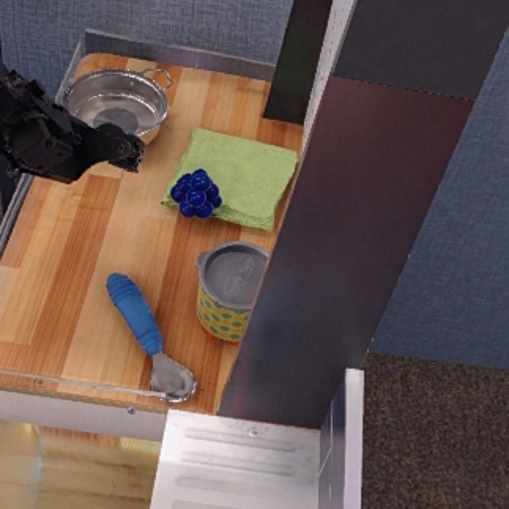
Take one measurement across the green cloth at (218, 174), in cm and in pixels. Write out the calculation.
Real size ≈ 10.3 cm
Endpoints: (178, 165), (283, 191)
Apparent size = √((283 - 178)² + (191 - 165)²) = 108 px
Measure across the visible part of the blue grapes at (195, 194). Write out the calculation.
Real size ≈ 4.4 cm
Endpoints: (184, 173), (208, 217)
Apparent size = √((208 - 184)² + (217 - 173)²) = 50 px
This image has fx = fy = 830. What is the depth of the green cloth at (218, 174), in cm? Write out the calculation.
Distance from the camera = focal length · real size / apparent size = 830 · 10.3 / 108 = 79.2 cm
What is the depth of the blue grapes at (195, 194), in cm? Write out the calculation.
Distance from the camera = focal length · real size / apparent size = 830 · 4.4 / 50 = 73.0 cm
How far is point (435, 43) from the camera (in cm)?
36.2
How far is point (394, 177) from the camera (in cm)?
42.6
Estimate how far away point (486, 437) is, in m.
1.236
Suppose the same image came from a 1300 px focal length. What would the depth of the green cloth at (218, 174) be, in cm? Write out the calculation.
Distance from the camera = focal length · real size / apparent size = 1300 · 10.3 / 108 = 124.0 cm
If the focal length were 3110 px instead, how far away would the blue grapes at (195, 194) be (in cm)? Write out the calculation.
Distance from the camera = focal length · real size / apparent size = 3110 · 4.4 / 50 = 273.7 cm
